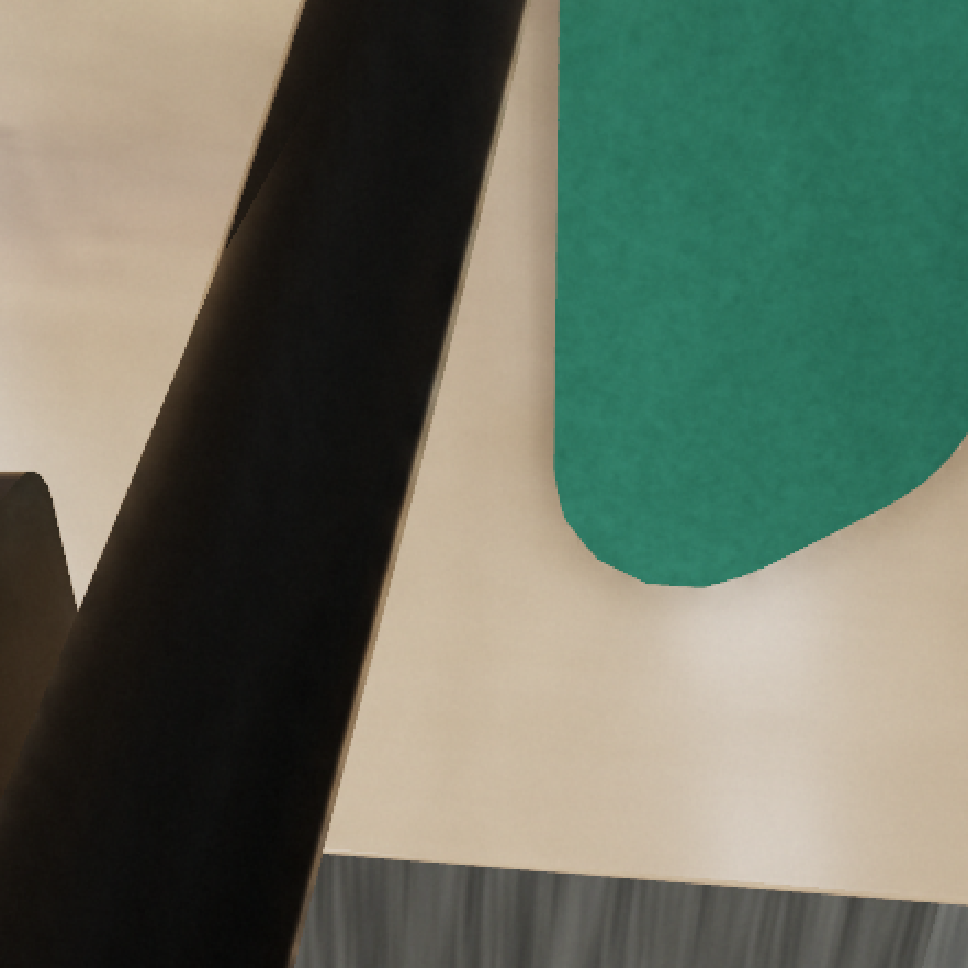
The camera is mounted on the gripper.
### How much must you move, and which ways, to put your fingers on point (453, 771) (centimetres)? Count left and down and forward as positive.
(4.1, 12.3, 11.2)

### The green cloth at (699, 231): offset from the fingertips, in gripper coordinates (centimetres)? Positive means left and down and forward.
(-0.2, 1.9, 10.5)

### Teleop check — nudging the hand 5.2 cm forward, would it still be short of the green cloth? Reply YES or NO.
YES

